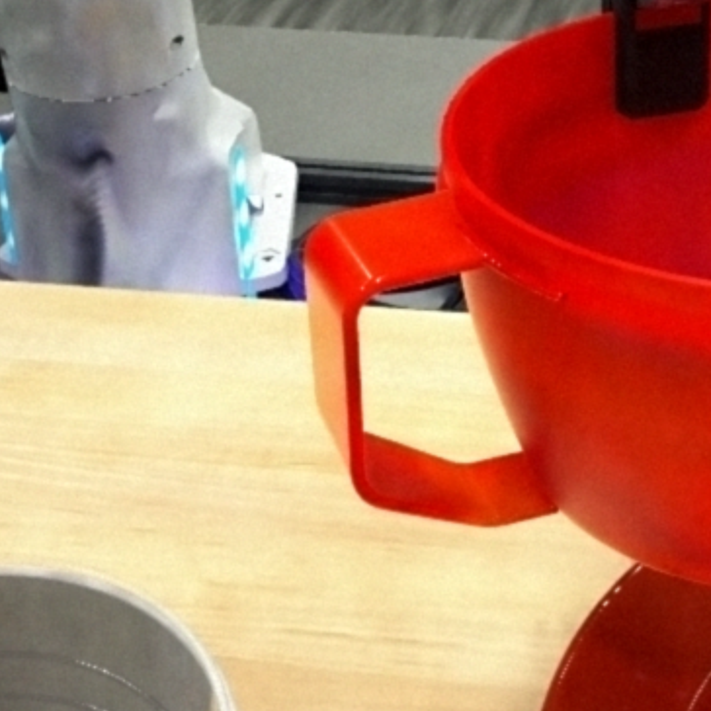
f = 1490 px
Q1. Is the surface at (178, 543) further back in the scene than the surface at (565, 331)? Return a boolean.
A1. true

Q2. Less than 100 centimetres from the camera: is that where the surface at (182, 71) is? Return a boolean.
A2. true

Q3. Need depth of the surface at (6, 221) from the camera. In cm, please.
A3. 94.0 centimetres

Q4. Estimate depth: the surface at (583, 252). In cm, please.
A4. 24.7 centimetres

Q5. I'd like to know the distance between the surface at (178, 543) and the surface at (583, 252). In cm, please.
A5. 22.7 centimetres

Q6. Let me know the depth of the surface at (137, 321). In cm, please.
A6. 55.0 centimetres

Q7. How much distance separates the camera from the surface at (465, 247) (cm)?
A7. 27.1 centimetres

